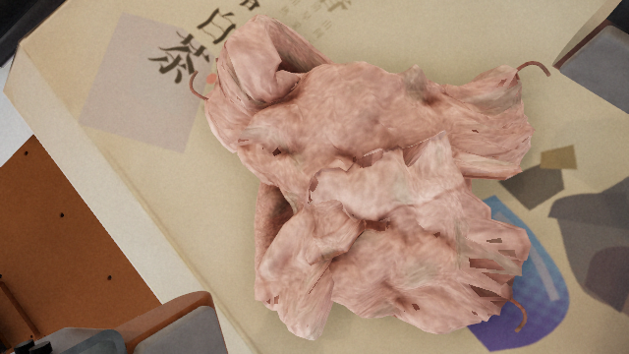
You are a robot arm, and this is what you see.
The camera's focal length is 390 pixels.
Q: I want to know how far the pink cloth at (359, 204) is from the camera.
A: Approximately 5.3in.
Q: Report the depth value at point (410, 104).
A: Approximately 5.7in.
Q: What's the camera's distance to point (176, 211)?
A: Approximately 6.9in.
